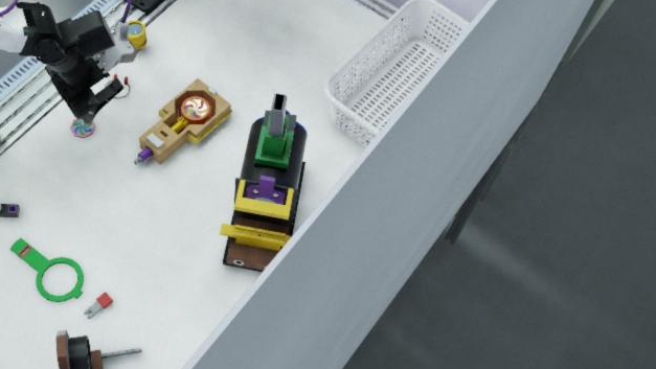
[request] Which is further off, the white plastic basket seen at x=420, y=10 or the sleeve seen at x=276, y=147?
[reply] white plastic basket
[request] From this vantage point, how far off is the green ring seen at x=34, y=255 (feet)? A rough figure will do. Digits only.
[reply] 5
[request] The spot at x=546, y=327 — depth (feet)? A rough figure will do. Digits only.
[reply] 8
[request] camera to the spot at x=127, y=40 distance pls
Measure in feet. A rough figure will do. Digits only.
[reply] 5
